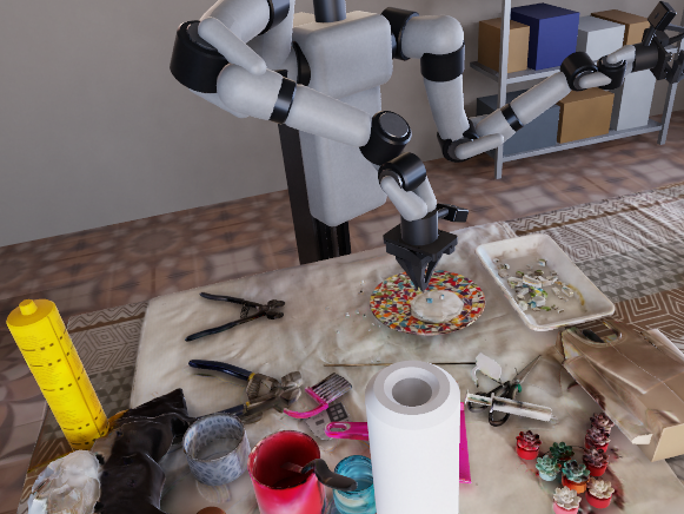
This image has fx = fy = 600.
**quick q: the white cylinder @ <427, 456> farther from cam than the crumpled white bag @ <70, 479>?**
no

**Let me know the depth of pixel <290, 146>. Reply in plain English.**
Estimated at 54 in.

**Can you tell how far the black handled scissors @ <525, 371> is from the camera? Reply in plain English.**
Roughly 37 in from the viewpoint.

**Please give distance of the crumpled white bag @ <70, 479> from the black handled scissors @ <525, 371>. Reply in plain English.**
Roughly 26 in in a straight line.

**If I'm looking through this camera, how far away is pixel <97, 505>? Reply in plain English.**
Estimated at 29 in.

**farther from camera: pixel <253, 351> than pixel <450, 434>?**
yes

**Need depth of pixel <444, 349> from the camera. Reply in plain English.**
39 in, roughly.

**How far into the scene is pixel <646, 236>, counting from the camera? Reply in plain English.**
That's 48 in.

